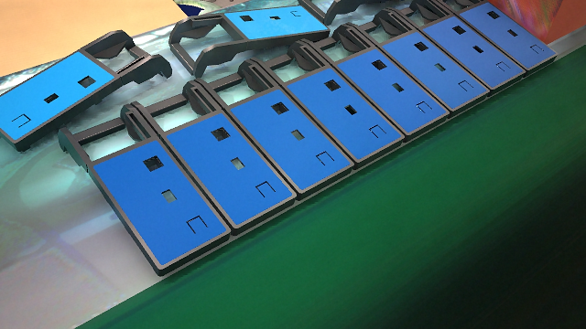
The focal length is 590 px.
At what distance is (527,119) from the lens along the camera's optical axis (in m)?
0.717

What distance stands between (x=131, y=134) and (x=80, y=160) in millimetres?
66

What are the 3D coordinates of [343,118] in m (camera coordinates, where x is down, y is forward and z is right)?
(-0.051, 0.648, 0.056)

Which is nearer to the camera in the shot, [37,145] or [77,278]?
[77,278]

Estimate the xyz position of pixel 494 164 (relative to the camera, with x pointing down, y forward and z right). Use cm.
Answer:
(0.1, 65.2, 22.4)

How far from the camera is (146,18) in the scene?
1.277m

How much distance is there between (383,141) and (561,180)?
0.201 metres

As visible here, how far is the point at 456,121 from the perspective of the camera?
702 mm

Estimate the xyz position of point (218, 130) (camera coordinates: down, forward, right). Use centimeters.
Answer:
(-3.5, 60.8, -7.7)

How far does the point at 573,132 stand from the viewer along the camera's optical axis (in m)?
0.706

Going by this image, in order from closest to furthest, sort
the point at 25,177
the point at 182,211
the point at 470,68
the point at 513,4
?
the point at 182,211 → the point at 25,177 → the point at 470,68 → the point at 513,4

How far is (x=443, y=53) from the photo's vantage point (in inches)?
29.75

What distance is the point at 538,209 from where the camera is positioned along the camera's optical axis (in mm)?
609

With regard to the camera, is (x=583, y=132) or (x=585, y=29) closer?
(x=583, y=132)

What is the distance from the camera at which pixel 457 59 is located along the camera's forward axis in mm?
752

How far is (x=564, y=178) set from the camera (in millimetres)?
646

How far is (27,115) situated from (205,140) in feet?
0.619

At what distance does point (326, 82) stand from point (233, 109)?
0.122m

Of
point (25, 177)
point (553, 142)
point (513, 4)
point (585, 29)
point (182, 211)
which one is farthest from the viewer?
point (585, 29)

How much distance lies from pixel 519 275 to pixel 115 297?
36.2 cm

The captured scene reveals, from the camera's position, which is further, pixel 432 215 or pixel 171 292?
pixel 432 215

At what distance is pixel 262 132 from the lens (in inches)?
24.11

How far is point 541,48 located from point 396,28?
0.200 metres
